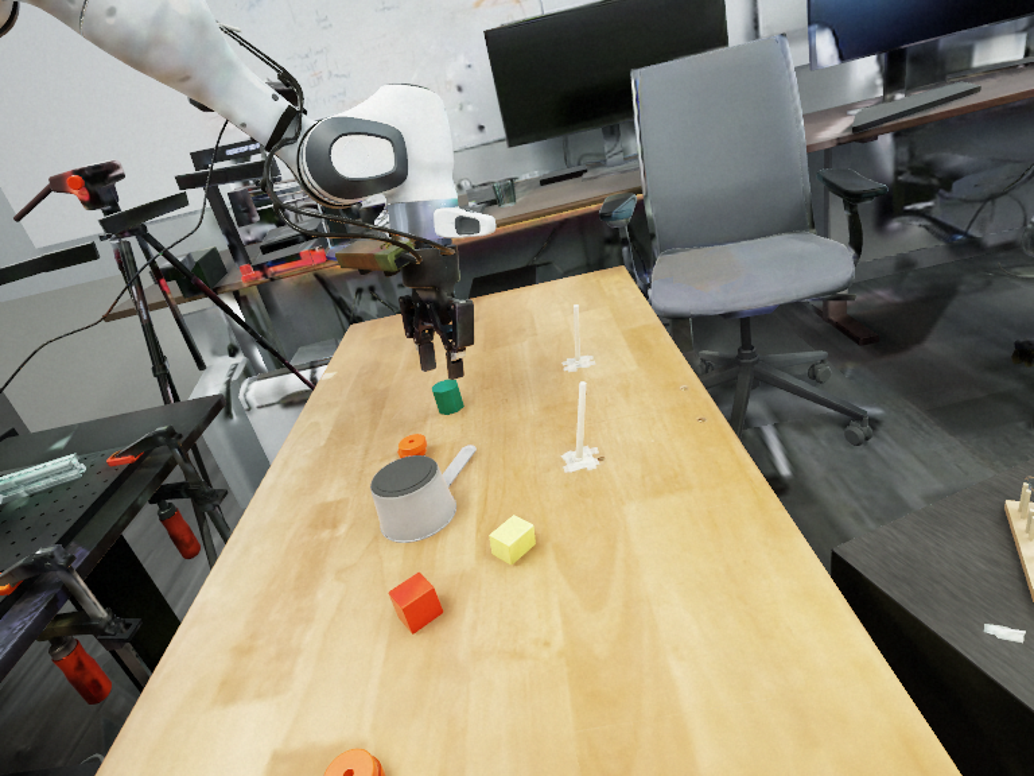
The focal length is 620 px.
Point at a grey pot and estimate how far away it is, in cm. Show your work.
Pixel: (422, 513)
Opposite edges: (419, 455), (438, 531)
Apparent span = √((438 - 419)² + (531 - 455)²) = 78 px
Real span ≈ 8.5 cm
Distance from the camera = focal length × real span / apparent span = 620 × 8.5 / 78 = 67.6 cm
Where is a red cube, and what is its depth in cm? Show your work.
Pixel: (424, 600)
Opposite edges: (402, 582), (429, 622)
Apparent span = √((429 - 402)² + (622 - 582)²) = 48 px
Real span ≈ 4.2 cm
Distance from the camera = focal length × real span / apparent span = 620 × 4.2 / 48 = 54.2 cm
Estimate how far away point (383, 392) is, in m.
0.998
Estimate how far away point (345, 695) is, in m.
0.497
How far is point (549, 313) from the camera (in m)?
1.149
